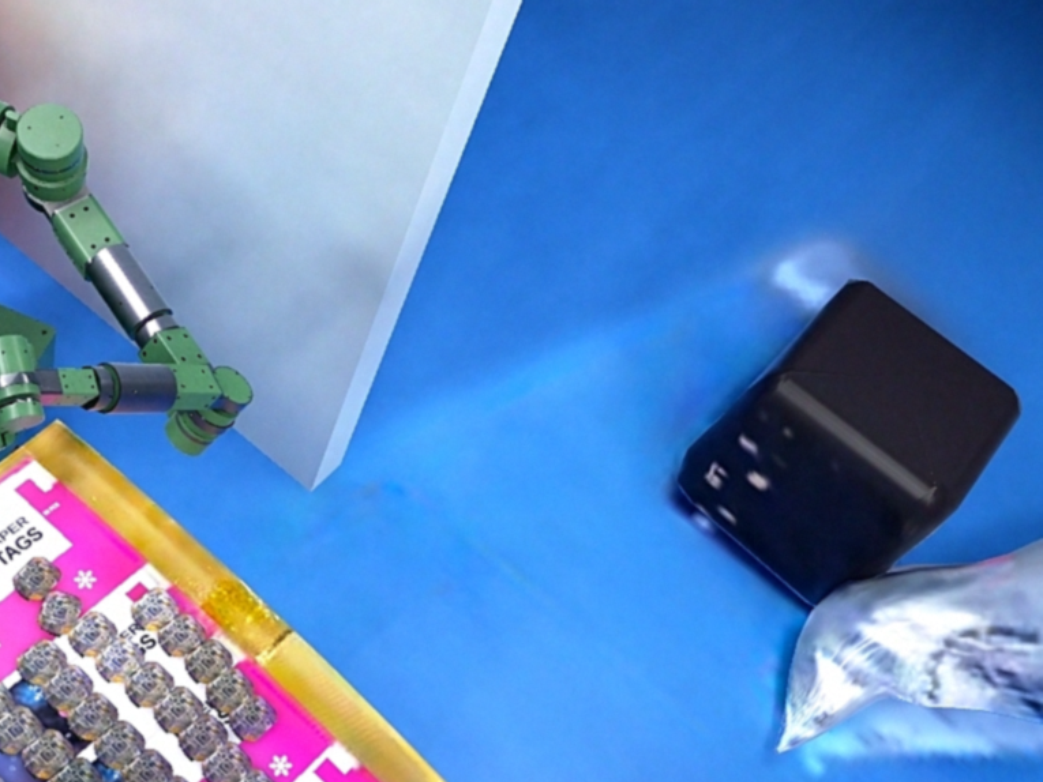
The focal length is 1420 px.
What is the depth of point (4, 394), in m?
1.531
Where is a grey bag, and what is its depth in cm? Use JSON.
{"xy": [841, 668], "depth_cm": 281.7}
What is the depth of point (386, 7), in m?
2.031
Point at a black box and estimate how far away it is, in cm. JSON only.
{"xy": [825, 485], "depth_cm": 283.7}
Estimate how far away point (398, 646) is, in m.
2.825
